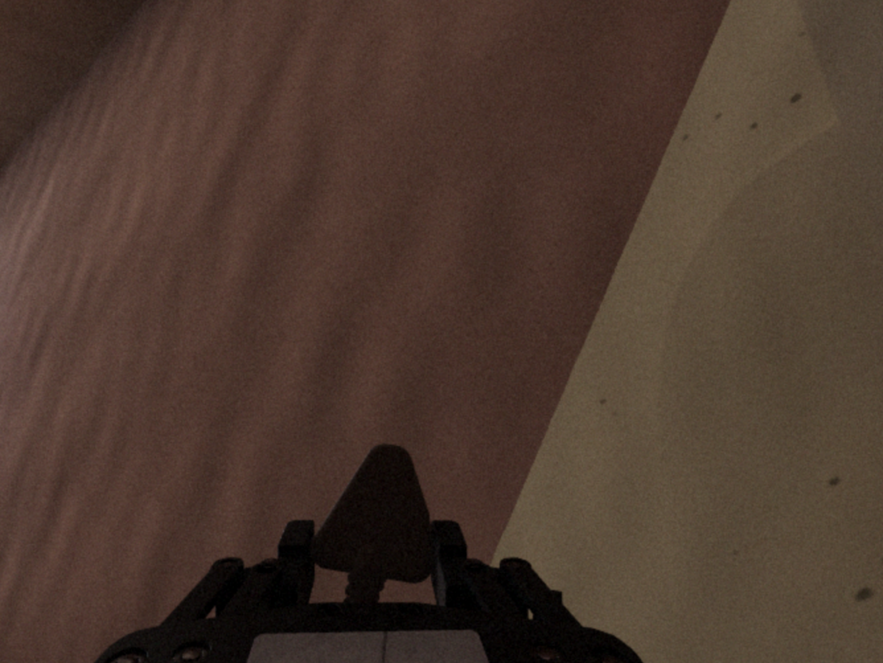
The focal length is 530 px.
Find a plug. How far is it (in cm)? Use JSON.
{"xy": [378, 539], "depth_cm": 14.9}
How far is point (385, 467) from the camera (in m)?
0.155
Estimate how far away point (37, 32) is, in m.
1.544
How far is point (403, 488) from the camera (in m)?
0.153
